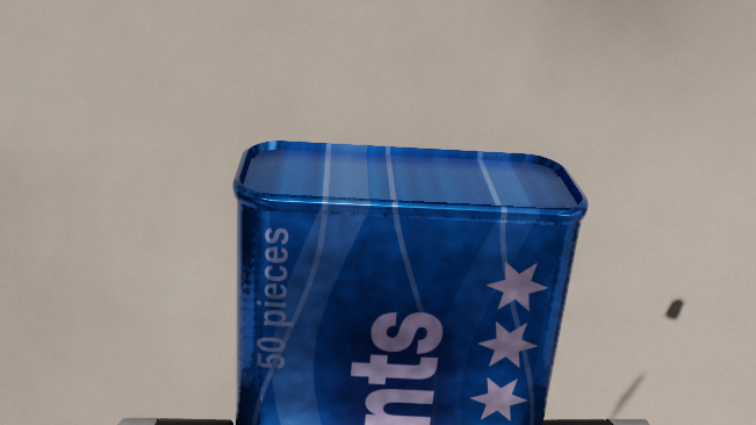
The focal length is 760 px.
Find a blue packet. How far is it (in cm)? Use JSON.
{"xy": [388, 344], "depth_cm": 8.8}
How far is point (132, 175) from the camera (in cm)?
21.9
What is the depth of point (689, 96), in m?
0.210
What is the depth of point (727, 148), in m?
0.216
